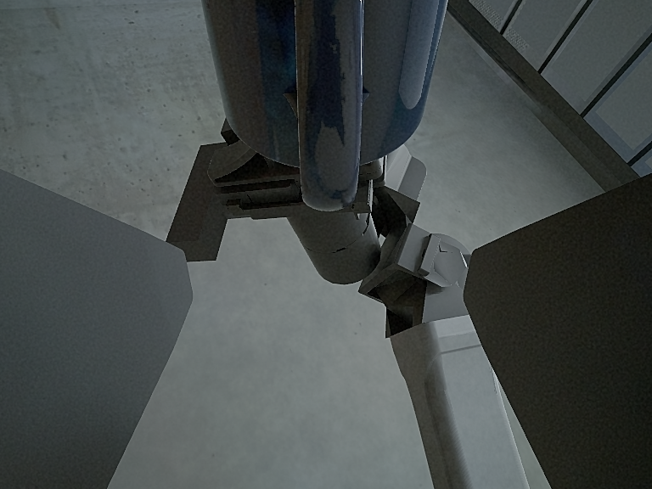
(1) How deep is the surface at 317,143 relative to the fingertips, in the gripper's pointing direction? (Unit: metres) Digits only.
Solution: 0.032
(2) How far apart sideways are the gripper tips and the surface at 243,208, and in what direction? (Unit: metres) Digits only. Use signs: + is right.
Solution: -0.050
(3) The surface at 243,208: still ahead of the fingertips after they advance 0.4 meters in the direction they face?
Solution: no
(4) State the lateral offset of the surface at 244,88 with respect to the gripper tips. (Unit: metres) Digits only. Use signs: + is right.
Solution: -0.027
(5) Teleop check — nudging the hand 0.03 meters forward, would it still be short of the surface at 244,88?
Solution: yes
